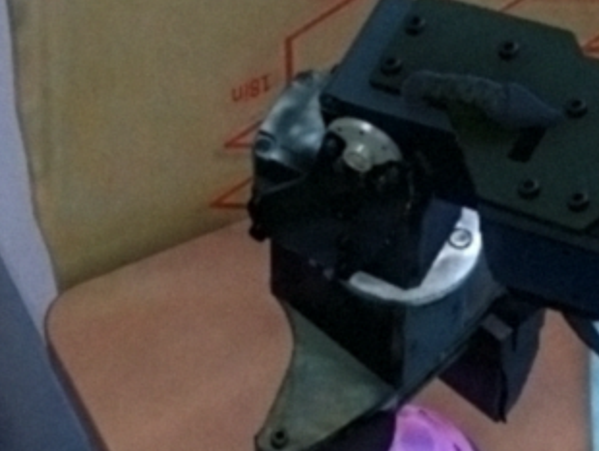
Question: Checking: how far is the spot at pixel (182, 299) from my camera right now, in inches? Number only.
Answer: 39.3

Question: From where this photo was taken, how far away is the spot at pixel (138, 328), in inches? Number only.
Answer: 39.1

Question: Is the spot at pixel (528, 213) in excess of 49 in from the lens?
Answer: nope

